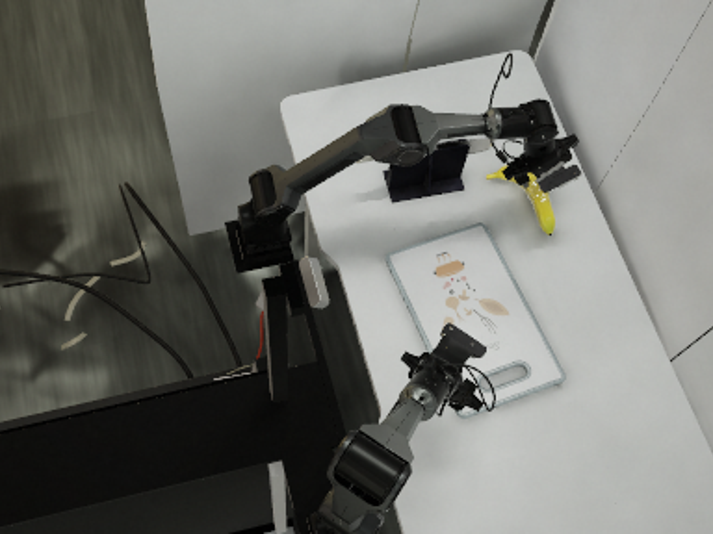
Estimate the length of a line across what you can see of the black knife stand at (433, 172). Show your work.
Real size: about 16.8 cm
Edges: (384, 181), (463, 167)
Size in the image = sqrt((463 - 384)^2 + (181 - 167)^2) = 80 px
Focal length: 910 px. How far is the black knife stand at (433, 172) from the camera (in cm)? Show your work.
Distance = focal length * real size / size in the image = 910 * 16.8 / 80 = 191.1 cm
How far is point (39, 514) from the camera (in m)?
1.614
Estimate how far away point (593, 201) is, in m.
1.908
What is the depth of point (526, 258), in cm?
184.7
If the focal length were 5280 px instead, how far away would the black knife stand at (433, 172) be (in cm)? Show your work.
Distance = focal length * real size / size in the image = 5280 * 16.8 / 80 = 1108.8 cm
